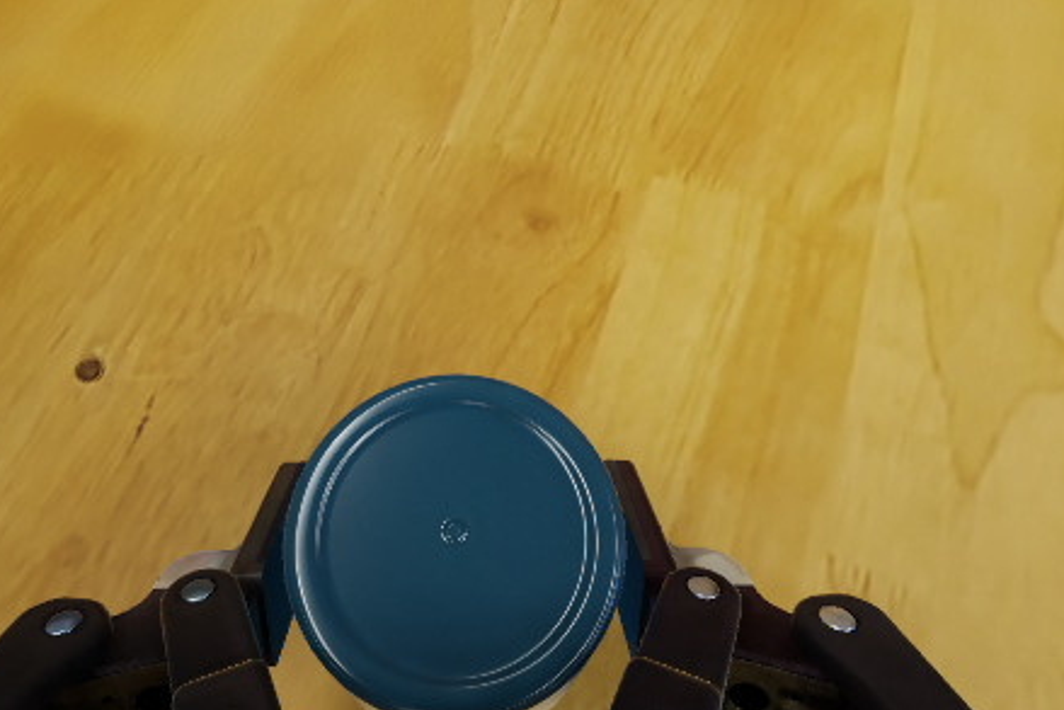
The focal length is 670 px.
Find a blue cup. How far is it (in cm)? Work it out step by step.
Position in the image: (485, 590)
Opposite edges: (284, 553), (624, 553)
Size in the image = 624 - 284 = 340 px
True size ≈ 5.3 cm
Distance from the camera = focal length * true size / size in the image = 670 * 5.3 / 340 = 10.4 cm
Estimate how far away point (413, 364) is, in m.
0.21
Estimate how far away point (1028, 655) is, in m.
0.18
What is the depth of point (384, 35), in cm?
26.7
